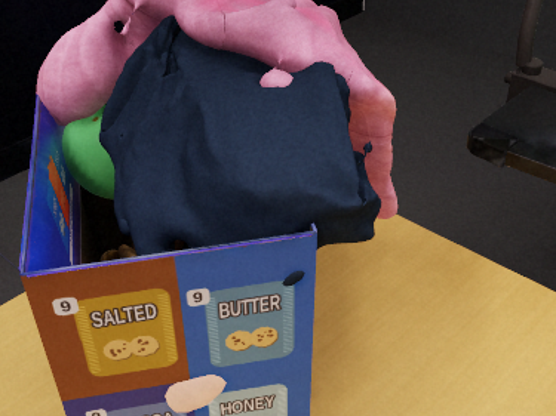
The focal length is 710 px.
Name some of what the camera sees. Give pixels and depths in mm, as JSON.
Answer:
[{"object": "dark blue cloth", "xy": [267, 160], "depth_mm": 376}]

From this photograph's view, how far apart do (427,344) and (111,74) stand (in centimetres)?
34.4

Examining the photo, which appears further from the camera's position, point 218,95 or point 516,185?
point 516,185

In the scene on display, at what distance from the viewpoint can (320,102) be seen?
38.2 cm

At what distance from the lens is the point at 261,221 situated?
0.383 m

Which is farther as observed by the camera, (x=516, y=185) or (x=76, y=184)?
(x=516, y=185)

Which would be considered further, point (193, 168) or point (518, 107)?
point (518, 107)

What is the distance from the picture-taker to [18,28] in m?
2.042

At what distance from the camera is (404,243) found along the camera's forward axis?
72.1cm

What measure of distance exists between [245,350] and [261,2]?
0.715 ft

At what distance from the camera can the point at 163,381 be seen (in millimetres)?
423

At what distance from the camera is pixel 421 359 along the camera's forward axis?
59.9cm

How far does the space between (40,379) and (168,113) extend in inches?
11.77

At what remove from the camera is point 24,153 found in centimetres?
221.3

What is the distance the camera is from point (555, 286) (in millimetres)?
1736

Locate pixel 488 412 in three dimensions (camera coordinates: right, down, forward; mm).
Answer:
(164, 159, 554)

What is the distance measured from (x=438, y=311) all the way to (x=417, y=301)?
2.2 centimetres

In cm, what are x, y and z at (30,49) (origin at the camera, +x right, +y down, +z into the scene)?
(-73.7, -47.2, 209.5)
